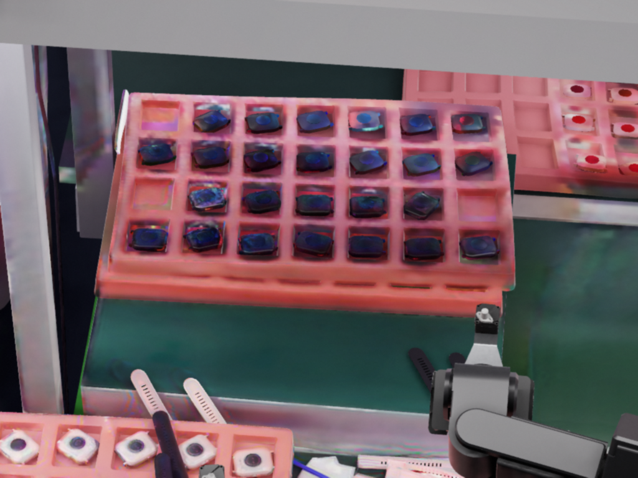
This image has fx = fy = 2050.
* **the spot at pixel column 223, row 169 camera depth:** 2.7 metres
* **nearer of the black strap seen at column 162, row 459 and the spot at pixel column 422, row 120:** the black strap seen at column 162, row 459
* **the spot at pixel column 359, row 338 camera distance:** 2.6 metres
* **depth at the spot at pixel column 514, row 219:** 2.9 metres
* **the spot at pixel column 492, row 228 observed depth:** 2.7 metres
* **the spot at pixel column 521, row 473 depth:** 2.0 metres
